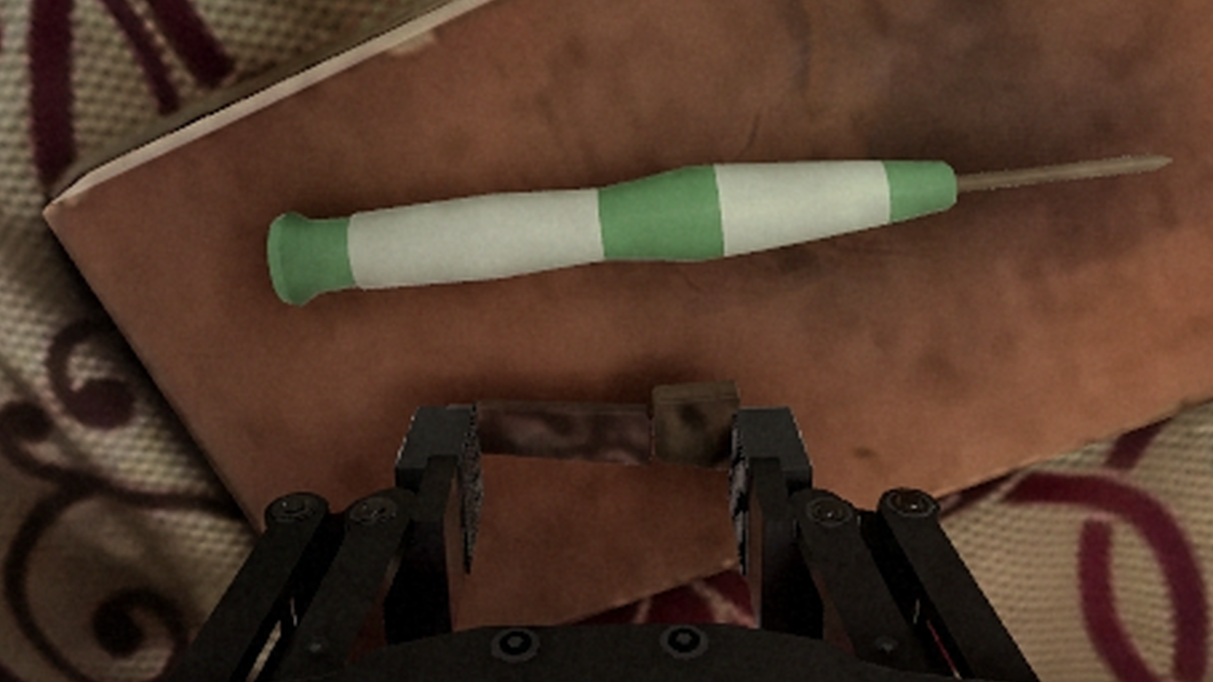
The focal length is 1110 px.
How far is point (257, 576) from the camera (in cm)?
12.4
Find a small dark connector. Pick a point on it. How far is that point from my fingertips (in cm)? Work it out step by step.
Where the fingertips would meet: at (604, 444), depth ≈ 16.6 cm
Small dark connector: at (506, 434), depth ≈ 16.3 cm
Ahead = object depth - fingertip depth = 16.3 - 16.6 = -0.3 cm
Right of the fingertips ≈ -1.4 cm
Down from the fingertips ≈ -0.2 cm
Total distance = √(ahead² + right² + down²) = √((-0.3)² + (-1.4)² + (-0.2)²) = 1.4 cm
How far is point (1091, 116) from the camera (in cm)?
17.1
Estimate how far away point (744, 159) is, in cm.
17.3
